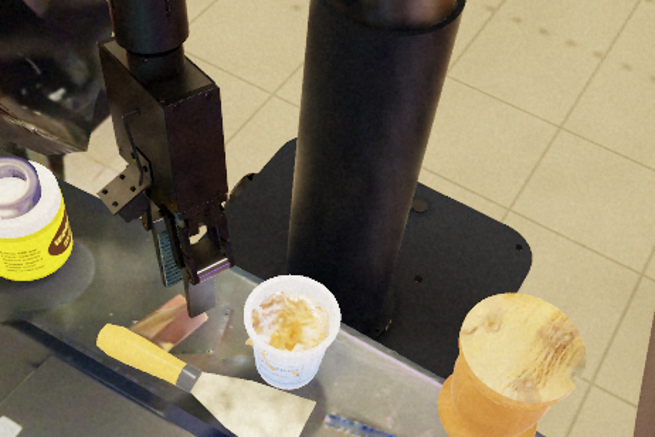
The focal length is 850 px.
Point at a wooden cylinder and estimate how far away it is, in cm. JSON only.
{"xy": [486, 392], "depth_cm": 60.5}
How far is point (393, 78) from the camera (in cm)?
85.5
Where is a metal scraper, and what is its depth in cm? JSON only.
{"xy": [274, 436], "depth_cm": 67.8}
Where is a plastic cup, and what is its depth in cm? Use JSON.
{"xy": [281, 304], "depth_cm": 67.9}
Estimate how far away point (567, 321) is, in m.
0.63
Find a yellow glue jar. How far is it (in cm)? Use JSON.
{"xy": [29, 249], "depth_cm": 71.1}
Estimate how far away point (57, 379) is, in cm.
66.8
